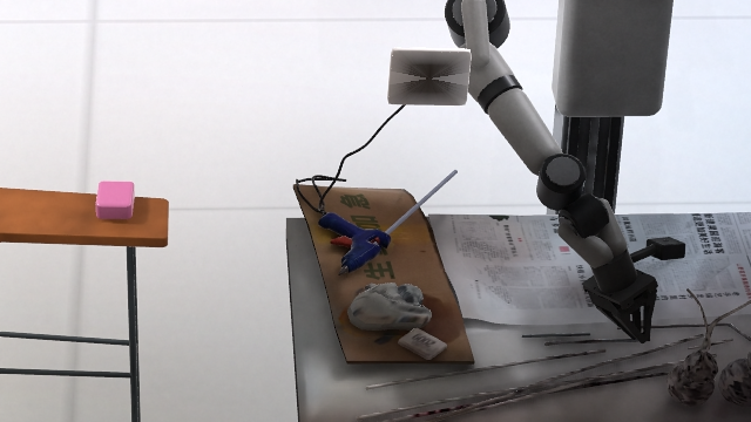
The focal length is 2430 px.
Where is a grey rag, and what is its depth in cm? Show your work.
Position in the image: (365, 306)
Edges: (349, 306), (424, 306)
Size in the image = 424 - 349 = 75 px
True size ≈ 10.8 cm
Distance = focal length × true size / size in the image = 2430 × 10.8 / 75 = 349.9 cm
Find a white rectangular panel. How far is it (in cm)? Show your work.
Position in the image: (442, 79)
Edges: (388, 75), (469, 77)
Size in the image = √((469 - 388)² + (77 - 75)²) = 81 px
True size ≈ 10.9 cm
Distance = focal length × true size / size in the image = 2430 × 10.9 / 81 = 327.0 cm
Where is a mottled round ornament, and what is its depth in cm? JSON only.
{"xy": [692, 373], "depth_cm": 330.6}
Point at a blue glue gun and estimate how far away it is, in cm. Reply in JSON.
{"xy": [354, 236], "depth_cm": 359.9}
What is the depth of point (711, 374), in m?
3.310
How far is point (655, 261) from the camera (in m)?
3.649
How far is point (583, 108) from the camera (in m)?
3.830
